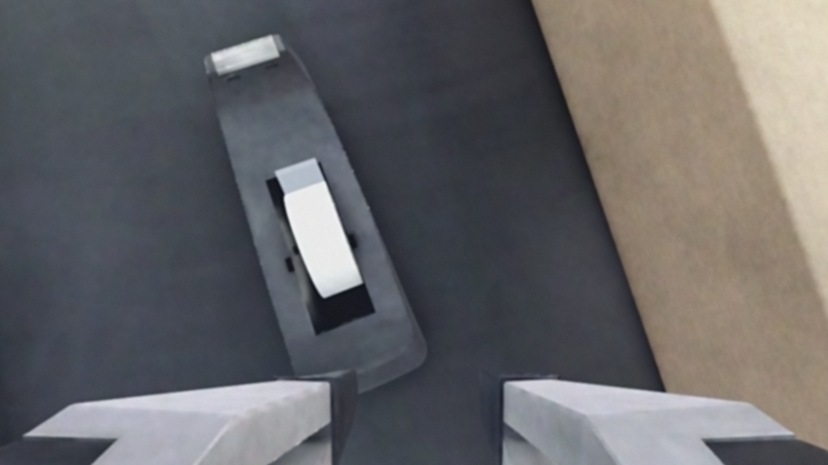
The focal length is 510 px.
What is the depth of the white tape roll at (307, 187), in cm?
23.2
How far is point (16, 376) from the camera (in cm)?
25.1
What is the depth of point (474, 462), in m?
0.267
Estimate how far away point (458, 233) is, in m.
0.281
